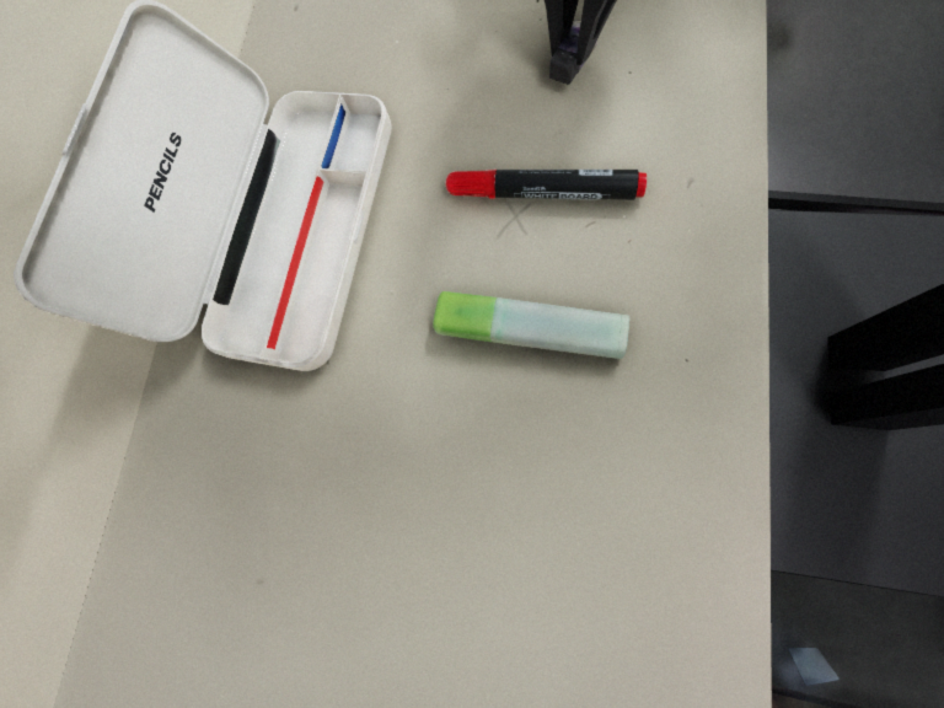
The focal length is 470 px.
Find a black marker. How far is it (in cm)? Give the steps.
Position in the image: (625, 180)
Opposite edges: (495, 184), (646, 184)
Size in the image = 646 − 495 = 151 px
Real size ≈ 9.3 cm
Distance = focal length × real size / size in the image = 470 × 9.3 / 151 = 28.9 cm
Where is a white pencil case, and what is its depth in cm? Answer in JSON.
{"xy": [157, 129], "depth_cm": 29.5}
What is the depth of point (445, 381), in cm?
29.2
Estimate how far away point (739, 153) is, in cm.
30.0
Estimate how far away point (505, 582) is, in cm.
26.0
